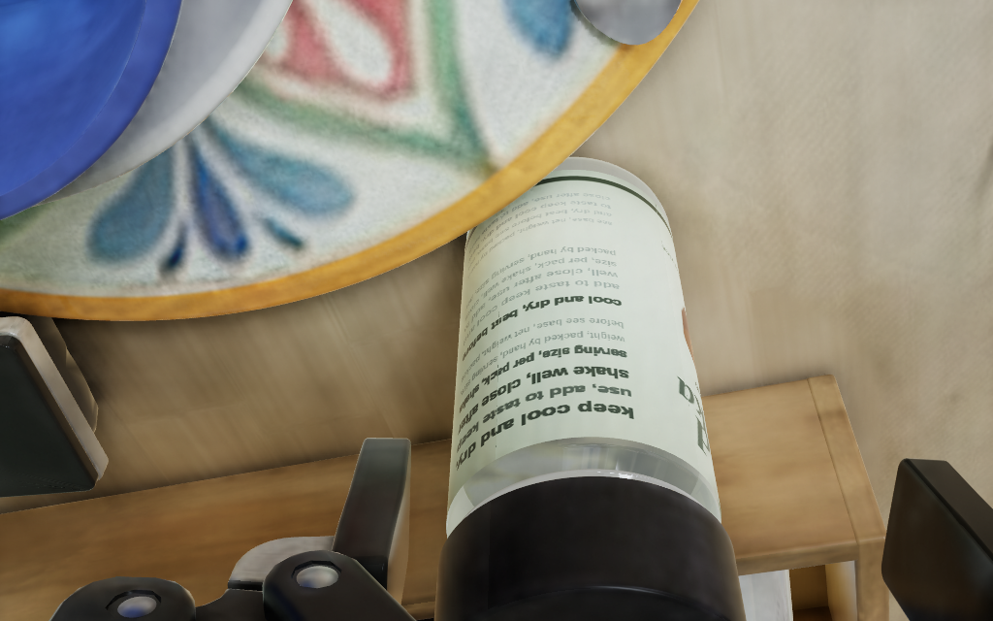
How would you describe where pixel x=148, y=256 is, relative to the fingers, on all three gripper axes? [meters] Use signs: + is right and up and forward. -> (-0.099, 0.023, 0.061)
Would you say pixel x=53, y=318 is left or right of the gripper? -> left
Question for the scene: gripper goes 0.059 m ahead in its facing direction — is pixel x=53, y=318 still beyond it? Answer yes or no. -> yes
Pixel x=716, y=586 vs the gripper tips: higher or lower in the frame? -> lower
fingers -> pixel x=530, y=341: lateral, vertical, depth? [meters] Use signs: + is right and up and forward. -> (-0.018, 0.019, 0.015)
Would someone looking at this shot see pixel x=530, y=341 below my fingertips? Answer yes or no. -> no
